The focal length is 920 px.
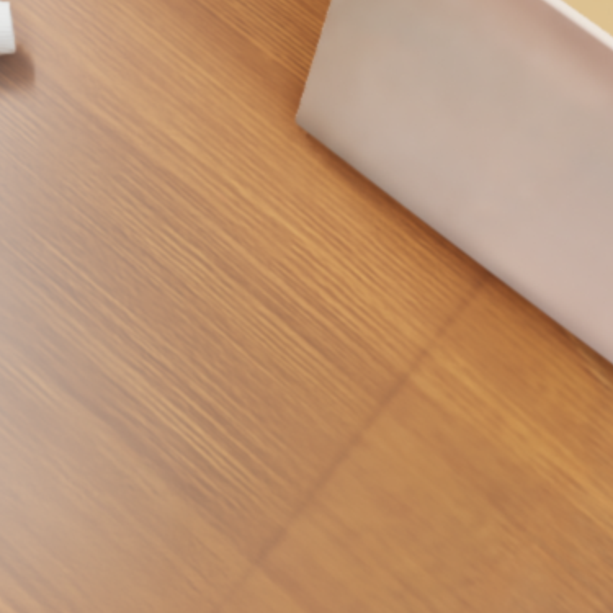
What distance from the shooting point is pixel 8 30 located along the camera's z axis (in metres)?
0.298

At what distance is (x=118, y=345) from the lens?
278mm

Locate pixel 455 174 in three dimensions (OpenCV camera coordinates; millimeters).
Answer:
(46, -41, 290)

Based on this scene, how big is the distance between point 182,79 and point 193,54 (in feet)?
0.038

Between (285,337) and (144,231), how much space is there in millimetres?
57

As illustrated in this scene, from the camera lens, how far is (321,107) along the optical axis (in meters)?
0.308

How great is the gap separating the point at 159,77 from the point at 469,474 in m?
0.170

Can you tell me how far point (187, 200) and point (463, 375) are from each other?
0.350ft

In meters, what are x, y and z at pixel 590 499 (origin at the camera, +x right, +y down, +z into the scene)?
(0.090, 0.061, 0.285)

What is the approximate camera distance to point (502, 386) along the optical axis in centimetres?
29.6

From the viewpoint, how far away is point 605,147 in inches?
9.68

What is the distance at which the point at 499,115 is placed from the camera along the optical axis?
10.28 inches

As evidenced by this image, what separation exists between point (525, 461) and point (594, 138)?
0.102 metres

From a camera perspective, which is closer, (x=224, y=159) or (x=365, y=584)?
(x=365, y=584)

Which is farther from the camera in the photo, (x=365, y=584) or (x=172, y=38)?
(x=172, y=38)

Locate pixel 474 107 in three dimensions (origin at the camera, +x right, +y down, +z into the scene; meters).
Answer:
(0.047, -0.056, 0.265)

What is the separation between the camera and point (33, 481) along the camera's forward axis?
0.838 ft

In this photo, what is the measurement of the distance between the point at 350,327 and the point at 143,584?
4.06 inches

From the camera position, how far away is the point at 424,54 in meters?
0.263

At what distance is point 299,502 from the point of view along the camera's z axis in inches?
10.53
